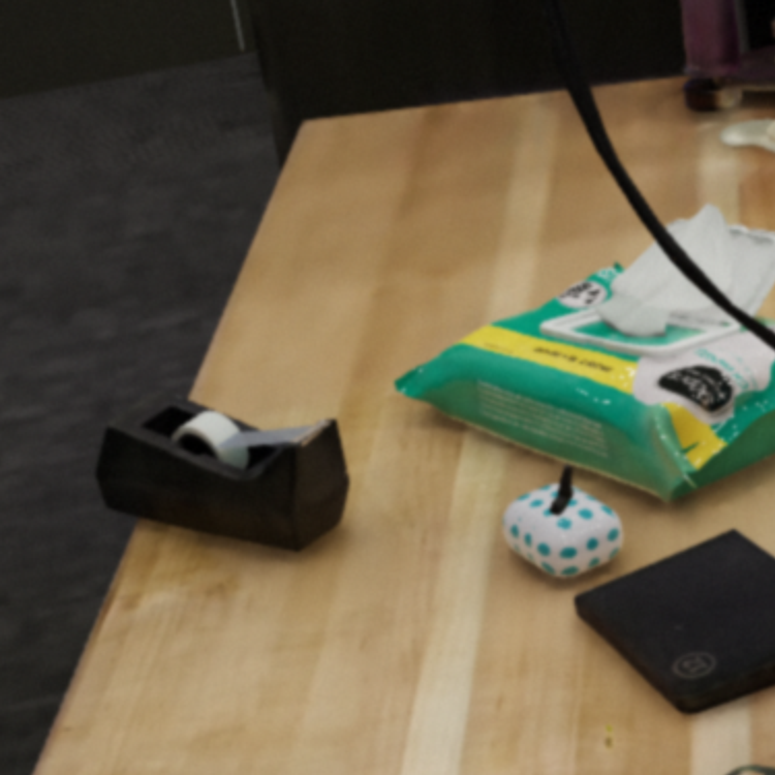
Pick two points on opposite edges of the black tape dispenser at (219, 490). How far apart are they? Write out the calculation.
Actual size ~ 6.4 cm
Edges: (212, 534), (232, 417)
Size in pixels = sqrt((232 - 212)**2 + (534 - 417)**2) = 119 px
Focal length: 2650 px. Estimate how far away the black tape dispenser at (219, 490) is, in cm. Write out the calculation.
Distance = focal length * actual size / size in pixels = 2650 * 6.4 / 119 = 142.5 cm
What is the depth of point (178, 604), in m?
1.379
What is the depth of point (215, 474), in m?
1.412
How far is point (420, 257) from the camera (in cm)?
176.5
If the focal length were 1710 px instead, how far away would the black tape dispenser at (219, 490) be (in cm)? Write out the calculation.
Distance = focal length * actual size / size in pixels = 1710 * 6.4 / 119 = 92.0 cm
